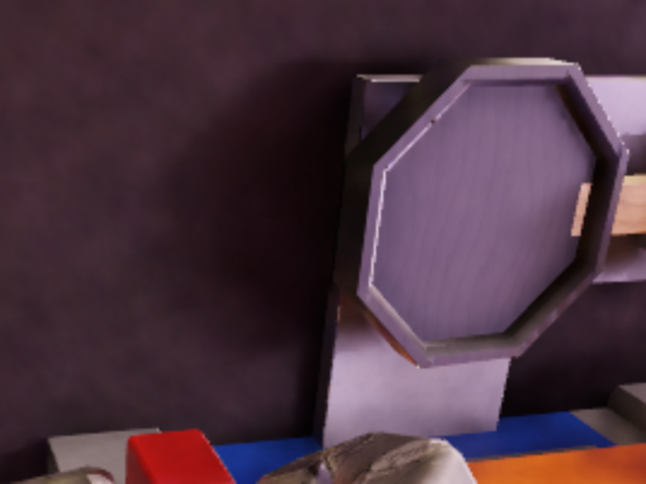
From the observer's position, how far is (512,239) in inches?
10.88

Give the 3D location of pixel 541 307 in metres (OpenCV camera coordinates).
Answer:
(0.057, 0.018, 0.284)

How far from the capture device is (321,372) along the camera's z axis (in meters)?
0.302

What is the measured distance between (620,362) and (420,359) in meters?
0.114

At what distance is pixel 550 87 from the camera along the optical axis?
10.51 inches

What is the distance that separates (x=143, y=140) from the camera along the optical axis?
0.861 ft

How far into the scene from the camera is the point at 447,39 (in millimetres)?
290

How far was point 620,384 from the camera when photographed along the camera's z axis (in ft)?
1.169

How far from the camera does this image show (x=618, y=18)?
311mm

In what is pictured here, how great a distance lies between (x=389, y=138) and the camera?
245 millimetres

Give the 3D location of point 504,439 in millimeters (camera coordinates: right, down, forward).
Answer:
(56, 62, 323)

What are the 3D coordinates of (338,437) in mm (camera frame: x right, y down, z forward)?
(5, 59, 304)

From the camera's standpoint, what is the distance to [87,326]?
0.888 ft
